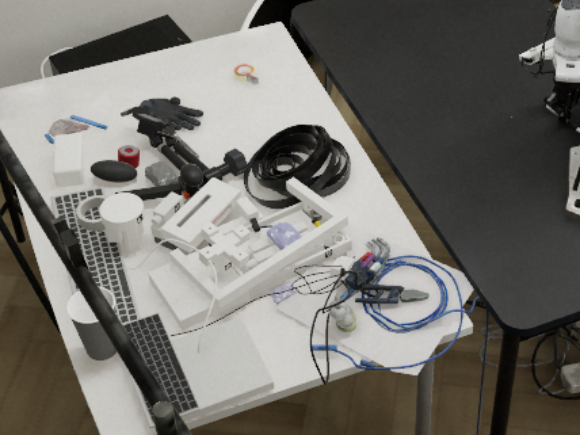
**Between the surface at [122, 15] and the pliers at [416, 294], which is at greater depth?**
the surface at [122, 15]

**Give me the range from the camera to the black strap roll at [289, 136]. Report lengths in feet.**
about 8.8 feet

**Could you check if the surface at [442, 27] is closer to the camera than 5 feet?**
no

**Can you measure the surface at [122, 15] to the black strap roll at [289, 136] (feet)?**
about 4.1 feet

